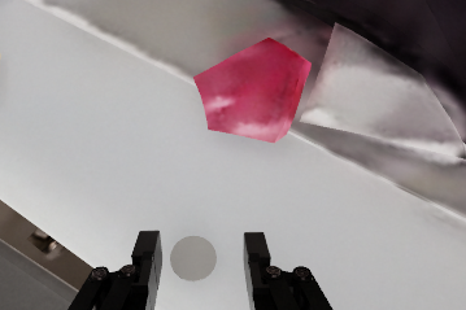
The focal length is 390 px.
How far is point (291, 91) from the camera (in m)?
0.215
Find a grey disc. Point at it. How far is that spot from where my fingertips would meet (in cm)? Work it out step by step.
Where the fingertips would meet: at (202, 246), depth ≈ 16.4 cm
Grey disc: at (186, 258), depth ≈ 19.0 cm
Forward = object depth - fingertip depth = 19.0 - 16.4 = 2.6 cm
Right of the fingertips ≈ -0.8 cm
Down from the fingertips ≈ 0.9 cm
Distance = sqrt(forward^2 + right^2 + down^2) = sqrt(2.6^2 + (-0.8)^2 + 0.9^2) = 2.9 cm
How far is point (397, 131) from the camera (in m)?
0.204
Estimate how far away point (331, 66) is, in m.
0.226
